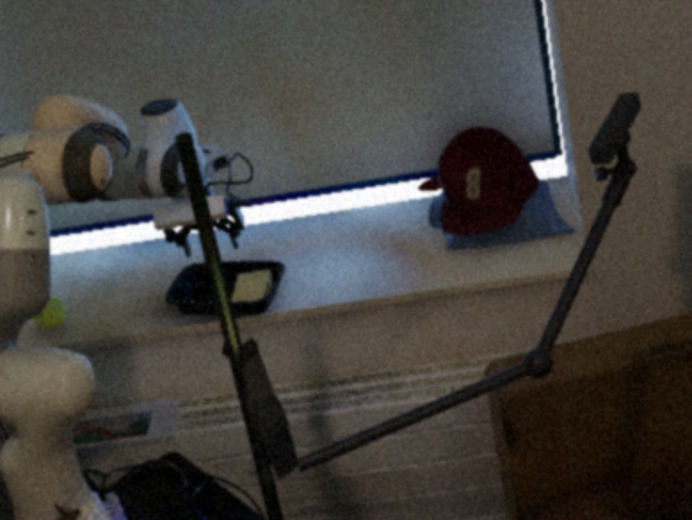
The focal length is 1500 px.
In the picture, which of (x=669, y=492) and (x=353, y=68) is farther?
(x=353, y=68)

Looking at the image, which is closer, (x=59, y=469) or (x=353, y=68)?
(x=59, y=469)

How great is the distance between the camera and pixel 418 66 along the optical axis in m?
3.01

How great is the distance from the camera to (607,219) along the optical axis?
2.22 meters

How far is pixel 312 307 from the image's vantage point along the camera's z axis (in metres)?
2.86

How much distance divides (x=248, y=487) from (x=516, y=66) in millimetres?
992

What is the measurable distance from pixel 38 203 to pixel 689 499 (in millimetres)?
1289

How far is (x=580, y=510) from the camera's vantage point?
2.71 meters

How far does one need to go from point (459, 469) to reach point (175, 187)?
0.81 m

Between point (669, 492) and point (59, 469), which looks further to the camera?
point (669, 492)

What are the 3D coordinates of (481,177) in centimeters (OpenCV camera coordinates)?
(26.6, -16.3, 293.3)

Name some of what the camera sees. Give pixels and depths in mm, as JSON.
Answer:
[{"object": "dark red cap", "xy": [490, 164], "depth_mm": 2945}]

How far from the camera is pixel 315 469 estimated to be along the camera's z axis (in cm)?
291.6

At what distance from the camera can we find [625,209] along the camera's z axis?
2749 millimetres

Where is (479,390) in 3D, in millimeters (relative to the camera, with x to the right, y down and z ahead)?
(191, 187, 2146)

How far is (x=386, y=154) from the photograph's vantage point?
3113 millimetres

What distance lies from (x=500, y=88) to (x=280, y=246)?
0.56 metres

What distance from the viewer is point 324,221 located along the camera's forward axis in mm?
3135
